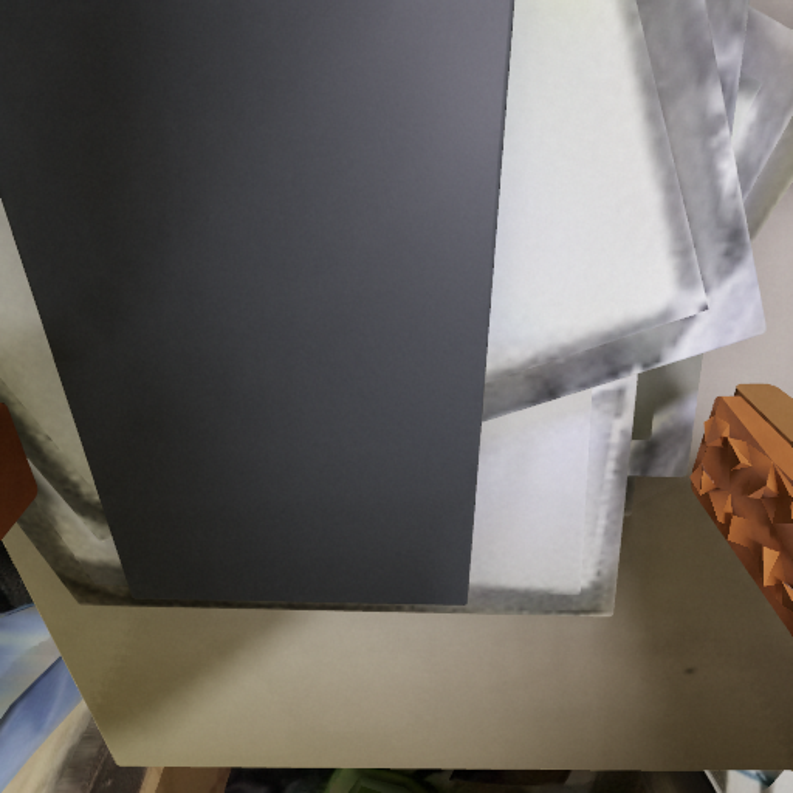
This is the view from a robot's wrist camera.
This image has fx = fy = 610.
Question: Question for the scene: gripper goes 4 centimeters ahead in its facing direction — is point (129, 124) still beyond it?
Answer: nope

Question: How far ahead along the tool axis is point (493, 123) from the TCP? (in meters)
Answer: 0.027 meters

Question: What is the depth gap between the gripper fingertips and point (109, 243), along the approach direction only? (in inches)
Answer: 1.1 inches

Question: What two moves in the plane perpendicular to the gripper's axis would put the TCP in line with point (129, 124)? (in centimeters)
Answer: left by 2.9 centimeters / up by 2.9 centimeters

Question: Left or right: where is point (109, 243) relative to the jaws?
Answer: left

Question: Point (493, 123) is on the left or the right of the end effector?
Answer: right

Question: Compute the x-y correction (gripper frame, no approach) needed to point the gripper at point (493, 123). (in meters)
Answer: right by 0.016 meters / up by 0.030 meters

